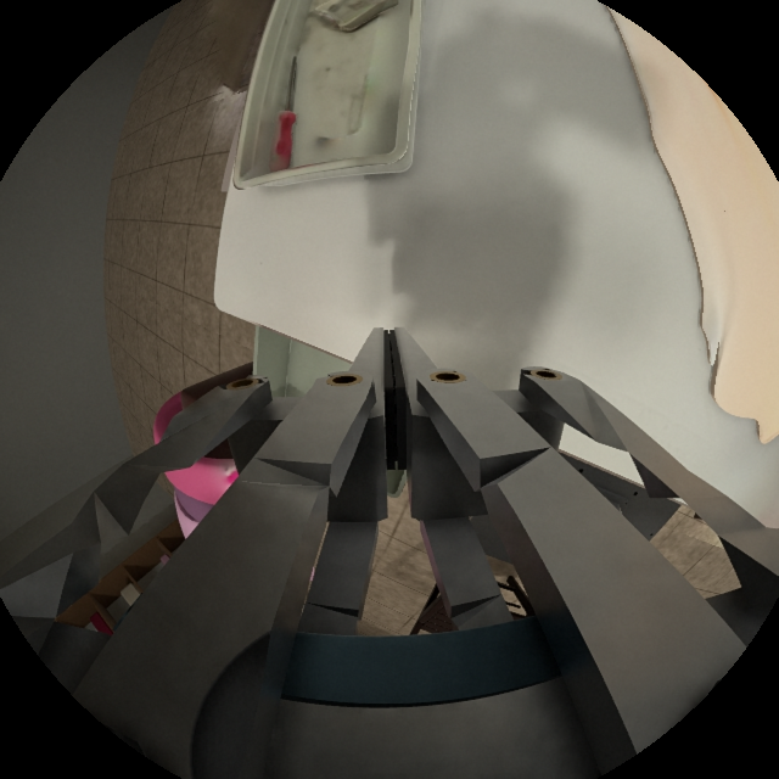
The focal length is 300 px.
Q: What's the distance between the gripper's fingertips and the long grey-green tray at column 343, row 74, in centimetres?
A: 23 cm.
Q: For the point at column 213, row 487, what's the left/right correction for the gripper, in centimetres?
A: 18 cm to the left.
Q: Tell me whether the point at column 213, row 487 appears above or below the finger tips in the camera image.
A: Below.
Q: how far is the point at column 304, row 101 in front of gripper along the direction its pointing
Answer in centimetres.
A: 10 cm.
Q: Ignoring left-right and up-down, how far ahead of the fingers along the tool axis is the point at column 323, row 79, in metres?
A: 0.10 m.
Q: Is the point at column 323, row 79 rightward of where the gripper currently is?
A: No.
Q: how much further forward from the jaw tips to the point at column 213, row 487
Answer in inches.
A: 4 in.
